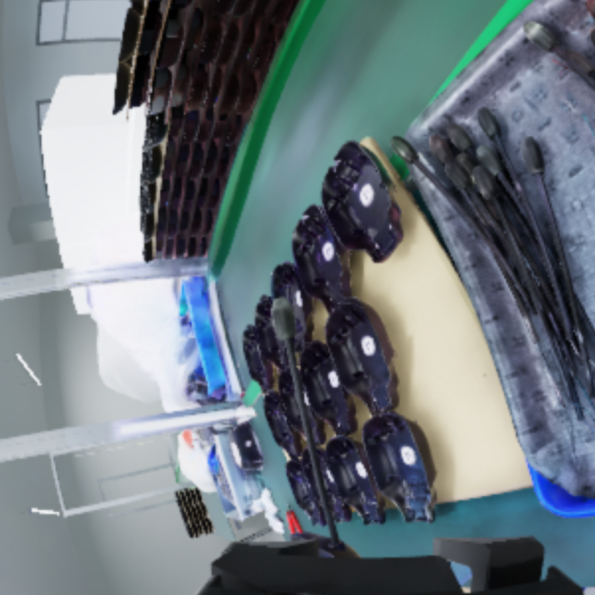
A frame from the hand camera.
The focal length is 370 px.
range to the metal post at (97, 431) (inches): 29
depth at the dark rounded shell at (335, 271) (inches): 17
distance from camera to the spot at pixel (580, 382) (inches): 8
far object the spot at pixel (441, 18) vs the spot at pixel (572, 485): spot at pixel (441, 18)
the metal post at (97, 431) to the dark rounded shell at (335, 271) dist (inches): 27
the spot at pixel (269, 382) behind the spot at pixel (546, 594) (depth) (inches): 23
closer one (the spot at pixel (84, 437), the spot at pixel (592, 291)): spot at pixel (592, 291)
